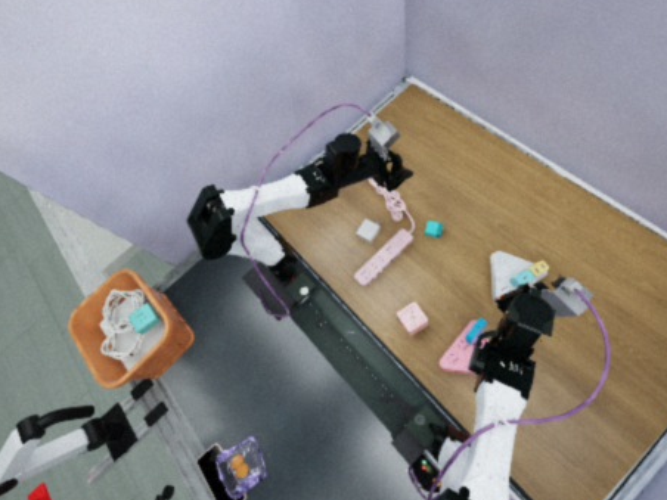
[request] If I'm looking through this camera, how far away is the long pink power strip near (x=403, y=235)? Reply in plain English.
[reply] Around 1045 millimetres.
[request] Depth of the pink cube near (x=419, y=319) from the viewer? Reply in plain English.
[reply] I'd estimate 918 millimetres.
[request] the depth at the snack near (x=232, y=462)? Reply in plain English.
[reply] About 897 millimetres.
[request] Which sits closer to the camera, the surface at (x=536, y=46) or the surface at (x=449, y=233), in this frame? Reply in plain English.
[reply] The surface at (x=536, y=46) is closest.
[request] From the camera, how far is the phone near (x=219, y=491)? Reply in plain English.
[reply] The phone near (x=219, y=491) sits about 899 millimetres away.
[request] What distance is the surface at (x=226, y=152) from the camera at? Reply in plain English.
[reply] It's roughly 1000 millimetres from the lens.
